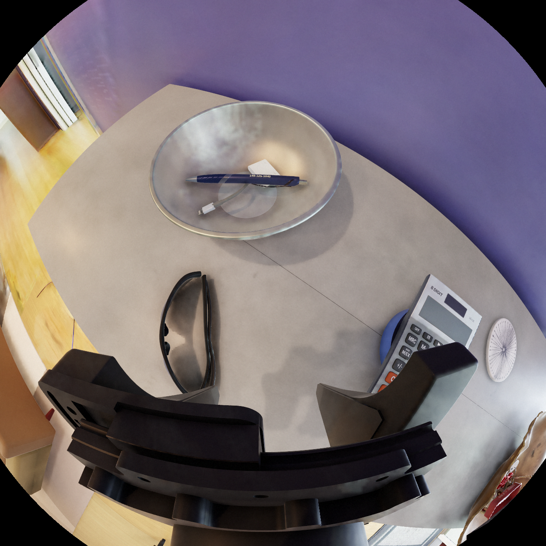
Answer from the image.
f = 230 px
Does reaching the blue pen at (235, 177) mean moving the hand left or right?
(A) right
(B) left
B
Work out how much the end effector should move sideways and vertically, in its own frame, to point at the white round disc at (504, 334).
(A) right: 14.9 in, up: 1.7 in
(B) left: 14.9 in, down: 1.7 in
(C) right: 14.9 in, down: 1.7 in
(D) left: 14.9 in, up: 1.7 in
C
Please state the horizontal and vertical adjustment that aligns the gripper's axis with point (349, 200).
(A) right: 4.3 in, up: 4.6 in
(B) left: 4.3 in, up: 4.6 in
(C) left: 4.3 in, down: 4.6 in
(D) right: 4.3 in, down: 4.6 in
A
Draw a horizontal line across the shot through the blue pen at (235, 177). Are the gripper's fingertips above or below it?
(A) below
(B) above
A
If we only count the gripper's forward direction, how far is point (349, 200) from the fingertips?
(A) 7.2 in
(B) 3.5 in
A
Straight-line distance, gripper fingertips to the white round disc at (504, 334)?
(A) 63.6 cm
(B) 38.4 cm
B
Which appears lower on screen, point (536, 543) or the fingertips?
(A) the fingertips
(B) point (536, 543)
B
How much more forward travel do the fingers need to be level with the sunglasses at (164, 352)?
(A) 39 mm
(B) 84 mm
A
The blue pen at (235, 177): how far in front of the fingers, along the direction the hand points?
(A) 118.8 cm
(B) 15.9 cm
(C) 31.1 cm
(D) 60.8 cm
B
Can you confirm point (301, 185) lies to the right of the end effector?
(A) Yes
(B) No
A
